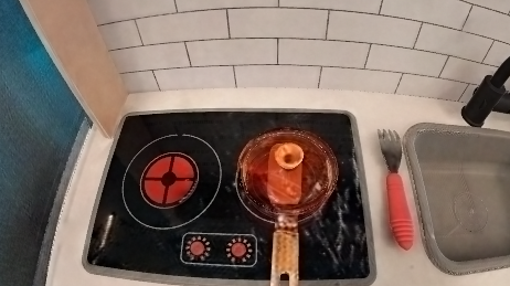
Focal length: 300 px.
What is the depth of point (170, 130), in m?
0.32
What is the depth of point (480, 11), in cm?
22.9
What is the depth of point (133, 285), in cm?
24.0
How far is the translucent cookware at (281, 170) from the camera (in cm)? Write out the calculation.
Physical size ~ 8.3 cm
Endpoints: (238, 170), (335, 170)
Apparent size = 335 - 238 = 97 px
Distance from the camera = focal length * physical size / apparent size = 300 * 8.3 / 97 = 25.7 cm
